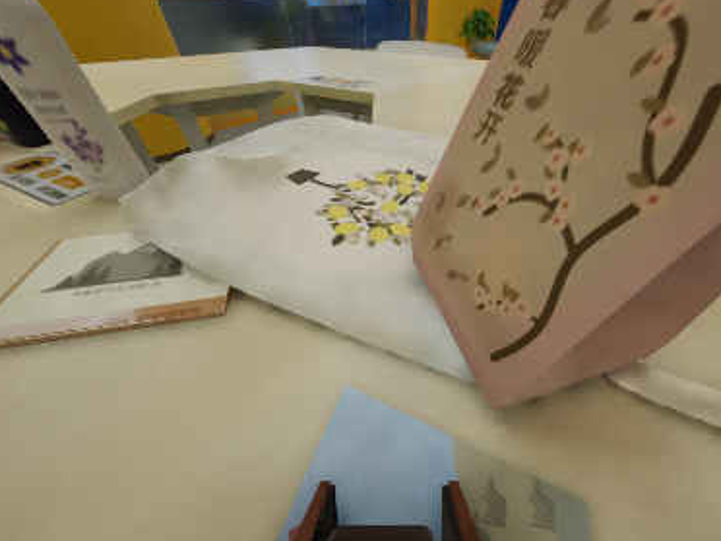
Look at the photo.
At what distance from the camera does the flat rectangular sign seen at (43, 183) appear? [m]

0.435 metres

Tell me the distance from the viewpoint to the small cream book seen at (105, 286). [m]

0.264 metres

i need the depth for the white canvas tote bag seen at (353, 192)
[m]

0.350 metres

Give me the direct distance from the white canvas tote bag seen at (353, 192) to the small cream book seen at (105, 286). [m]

0.240 metres

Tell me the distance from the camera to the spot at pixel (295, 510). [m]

0.142 metres

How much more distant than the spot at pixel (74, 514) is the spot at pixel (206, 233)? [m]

0.126 metres

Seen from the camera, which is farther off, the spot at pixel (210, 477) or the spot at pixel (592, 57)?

the spot at pixel (210, 477)

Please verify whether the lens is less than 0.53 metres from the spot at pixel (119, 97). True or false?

false

